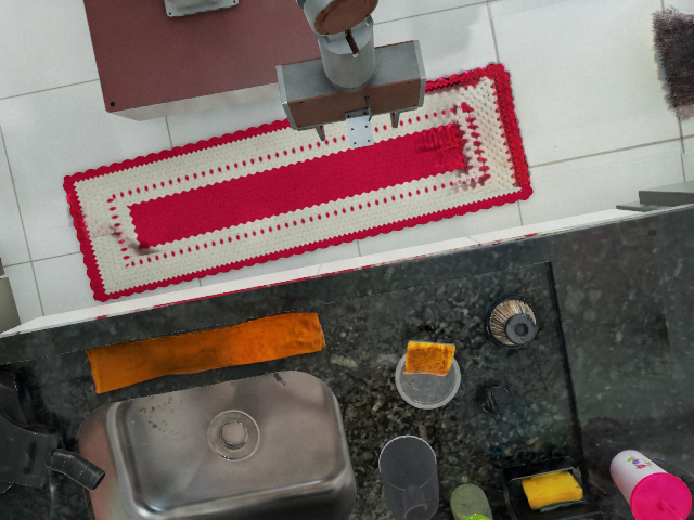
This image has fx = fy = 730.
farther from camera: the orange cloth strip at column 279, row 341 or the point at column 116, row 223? point at column 116, row 223
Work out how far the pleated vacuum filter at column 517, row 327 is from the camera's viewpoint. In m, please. 1.18
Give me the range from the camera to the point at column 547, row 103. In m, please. 2.12
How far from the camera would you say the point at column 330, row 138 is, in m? 2.13
